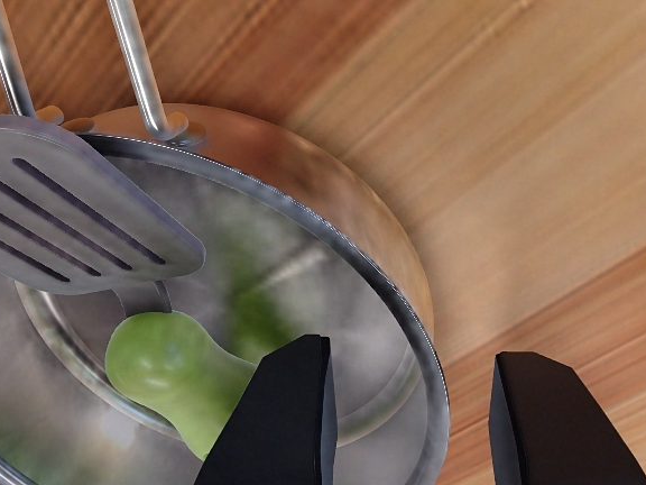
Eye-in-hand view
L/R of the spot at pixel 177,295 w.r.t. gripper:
left
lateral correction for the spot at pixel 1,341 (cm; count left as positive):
8.5
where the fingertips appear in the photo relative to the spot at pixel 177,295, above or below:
below
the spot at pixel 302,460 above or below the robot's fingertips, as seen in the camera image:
below
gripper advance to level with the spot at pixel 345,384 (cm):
1.7
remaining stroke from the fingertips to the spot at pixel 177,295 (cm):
2.1
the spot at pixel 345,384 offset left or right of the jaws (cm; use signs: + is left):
1.5
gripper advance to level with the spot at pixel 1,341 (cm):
1.3
